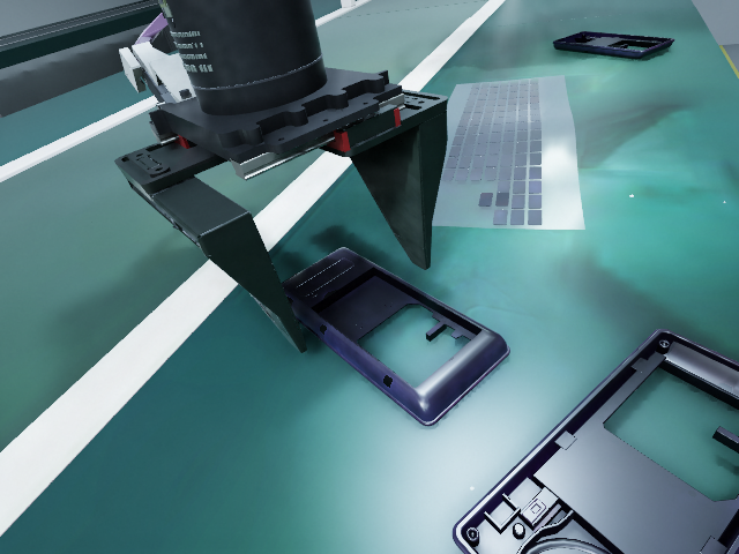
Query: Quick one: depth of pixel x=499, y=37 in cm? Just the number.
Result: 68.5
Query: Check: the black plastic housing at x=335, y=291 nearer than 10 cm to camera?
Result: Nope.
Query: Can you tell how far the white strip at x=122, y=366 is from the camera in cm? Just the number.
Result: 23.7
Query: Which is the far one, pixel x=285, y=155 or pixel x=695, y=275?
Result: pixel x=695, y=275
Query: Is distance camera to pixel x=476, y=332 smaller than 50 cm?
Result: Yep.
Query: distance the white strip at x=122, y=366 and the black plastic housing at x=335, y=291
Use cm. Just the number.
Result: 11.9
